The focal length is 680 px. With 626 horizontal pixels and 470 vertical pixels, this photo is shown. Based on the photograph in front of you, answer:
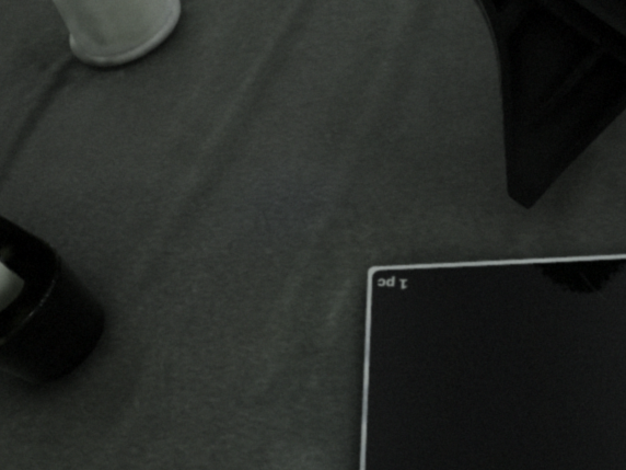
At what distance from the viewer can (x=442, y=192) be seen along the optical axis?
0.37 m

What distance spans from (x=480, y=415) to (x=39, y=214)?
0.30 m

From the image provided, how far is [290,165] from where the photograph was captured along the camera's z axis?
406 millimetres

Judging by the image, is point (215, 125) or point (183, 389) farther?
point (215, 125)

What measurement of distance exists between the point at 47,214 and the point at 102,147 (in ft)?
0.19

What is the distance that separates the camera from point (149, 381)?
0.35 m

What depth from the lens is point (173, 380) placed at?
1.142 ft

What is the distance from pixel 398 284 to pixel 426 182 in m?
0.07

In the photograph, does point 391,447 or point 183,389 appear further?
point 183,389

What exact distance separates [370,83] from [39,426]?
272 mm

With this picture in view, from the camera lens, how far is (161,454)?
0.33m

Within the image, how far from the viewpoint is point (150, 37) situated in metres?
0.49

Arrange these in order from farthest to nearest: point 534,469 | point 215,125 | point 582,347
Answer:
point 215,125
point 582,347
point 534,469

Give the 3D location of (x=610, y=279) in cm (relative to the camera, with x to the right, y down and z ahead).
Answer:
(13.2, 2.0, 30.5)

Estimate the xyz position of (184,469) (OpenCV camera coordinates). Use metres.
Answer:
(-0.060, 0.109, 0.321)

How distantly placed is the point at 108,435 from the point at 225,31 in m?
0.29

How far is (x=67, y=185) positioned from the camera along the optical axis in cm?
44.3

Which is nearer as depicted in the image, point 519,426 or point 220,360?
point 519,426

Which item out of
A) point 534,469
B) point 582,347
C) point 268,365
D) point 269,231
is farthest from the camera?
point 269,231

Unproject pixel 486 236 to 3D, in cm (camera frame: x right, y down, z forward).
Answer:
(8.9, 0.1, 34.8)

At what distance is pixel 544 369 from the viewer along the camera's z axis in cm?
29.1

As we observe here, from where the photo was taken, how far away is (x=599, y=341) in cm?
29.2

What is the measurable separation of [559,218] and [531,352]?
82 mm
